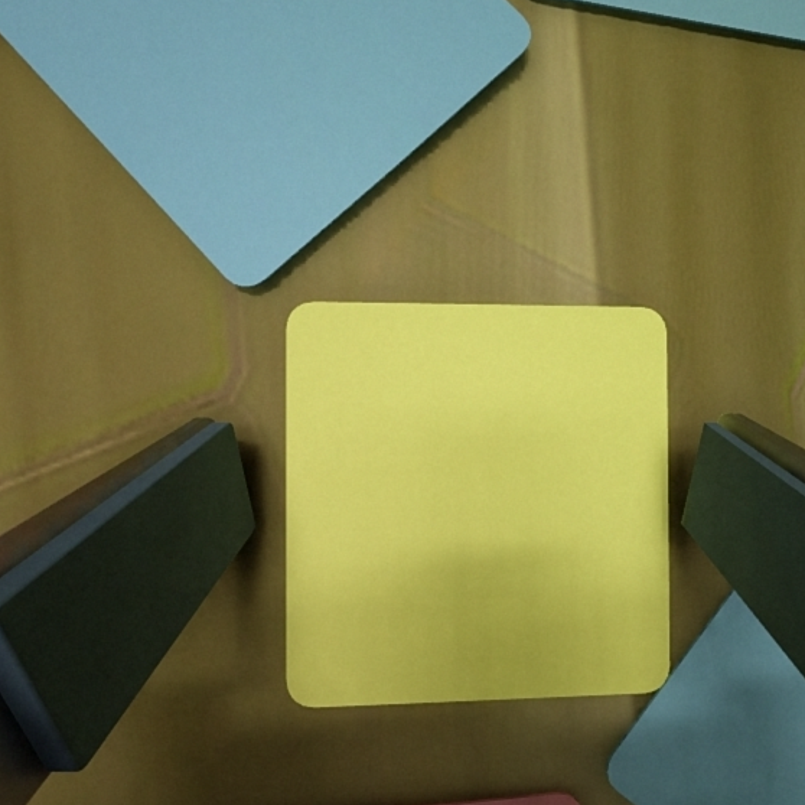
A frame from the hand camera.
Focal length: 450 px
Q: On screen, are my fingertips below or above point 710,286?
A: below
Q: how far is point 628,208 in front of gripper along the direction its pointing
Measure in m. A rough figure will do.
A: 0.03 m
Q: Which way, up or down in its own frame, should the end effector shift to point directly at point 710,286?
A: up
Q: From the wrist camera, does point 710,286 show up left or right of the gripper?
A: right
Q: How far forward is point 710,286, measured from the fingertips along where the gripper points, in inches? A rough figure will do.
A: 1 in
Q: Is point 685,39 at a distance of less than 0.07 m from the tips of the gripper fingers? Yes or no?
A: no
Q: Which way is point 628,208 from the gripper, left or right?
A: right
